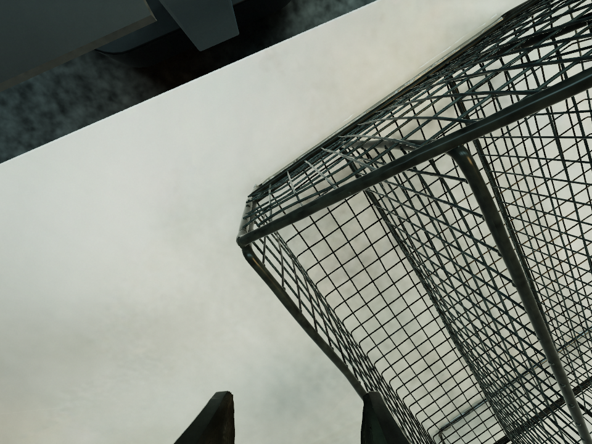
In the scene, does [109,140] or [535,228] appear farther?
[535,228]

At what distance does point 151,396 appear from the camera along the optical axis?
0.868 ft

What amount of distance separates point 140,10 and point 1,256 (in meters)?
0.189

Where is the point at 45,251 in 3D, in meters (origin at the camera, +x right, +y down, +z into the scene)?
(-0.174, 0.021, 0.218)

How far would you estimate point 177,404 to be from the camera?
0.888 feet

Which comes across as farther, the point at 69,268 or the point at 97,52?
the point at 97,52

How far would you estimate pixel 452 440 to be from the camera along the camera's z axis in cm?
33.3

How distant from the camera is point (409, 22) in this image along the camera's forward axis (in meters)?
0.195

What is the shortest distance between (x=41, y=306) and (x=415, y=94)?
11.46 inches

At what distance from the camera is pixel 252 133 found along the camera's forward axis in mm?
207

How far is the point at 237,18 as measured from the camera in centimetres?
72.5

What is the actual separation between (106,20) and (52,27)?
0.088ft

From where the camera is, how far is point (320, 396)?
28.8 centimetres

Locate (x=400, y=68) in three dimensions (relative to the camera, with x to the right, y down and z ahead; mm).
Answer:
(77, -111, 203)

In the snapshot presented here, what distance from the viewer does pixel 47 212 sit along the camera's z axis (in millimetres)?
210

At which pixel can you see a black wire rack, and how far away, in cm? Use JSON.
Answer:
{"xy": [372, 114], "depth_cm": 16.7}

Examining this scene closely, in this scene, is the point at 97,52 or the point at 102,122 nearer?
the point at 102,122

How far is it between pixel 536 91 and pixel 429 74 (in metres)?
0.117
